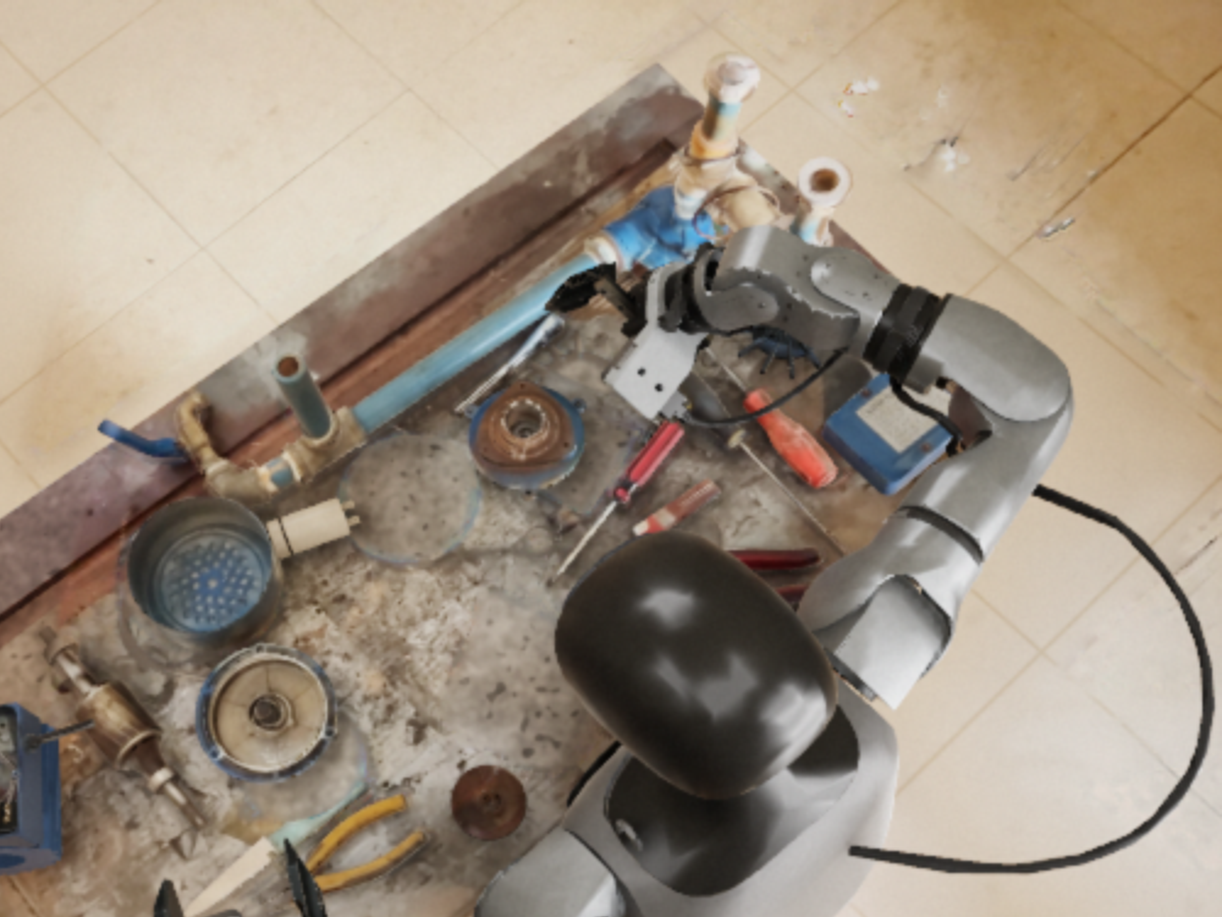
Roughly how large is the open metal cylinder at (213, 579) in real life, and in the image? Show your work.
Actual size ≈ 13.3 cm
Endpoints: (150, 516), (261, 626)
Size in the image = √((261 − 150)² + (626 − 516)²) = 156 px
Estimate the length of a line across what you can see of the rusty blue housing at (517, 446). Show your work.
Actual size ≈ 9.5 cm
Endpoints: (503, 486), (539, 386)
Size in the image = √((539 − 503)² + (486 − 386)²) = 106 px
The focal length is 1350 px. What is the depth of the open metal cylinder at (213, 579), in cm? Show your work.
Depth = focal length × actual size / size in the image = 1350 × 13.3 / 156 = 115.1 cm
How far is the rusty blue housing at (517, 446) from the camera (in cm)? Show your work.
Depth = focal length × actual size / size in the image = 1350 × 9.5 / 106 = 121.0 cm
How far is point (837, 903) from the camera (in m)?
0.988
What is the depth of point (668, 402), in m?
1.008
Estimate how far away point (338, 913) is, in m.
1.047
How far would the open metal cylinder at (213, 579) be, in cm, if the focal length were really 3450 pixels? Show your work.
Depth = focal length × actual size / size in the image = 3450 × 13.3 / 156 = 294.1 cm
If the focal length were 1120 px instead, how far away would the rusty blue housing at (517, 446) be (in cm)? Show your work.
Depth = focal length × actual size / size in the image = 1120 × 9.5 / 106 = 100.4 cm
